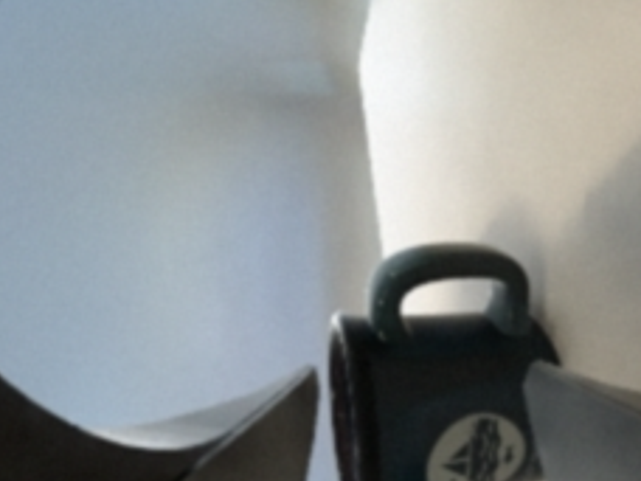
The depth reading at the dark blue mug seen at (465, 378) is 19.6 centimeters.
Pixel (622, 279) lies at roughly 16.0 centimeters from the camera.
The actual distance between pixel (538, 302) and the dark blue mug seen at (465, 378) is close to 6.0 centimeters.
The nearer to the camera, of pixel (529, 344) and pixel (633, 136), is pixel (633, 136).
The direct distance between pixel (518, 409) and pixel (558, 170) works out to 10.4 centimeters.
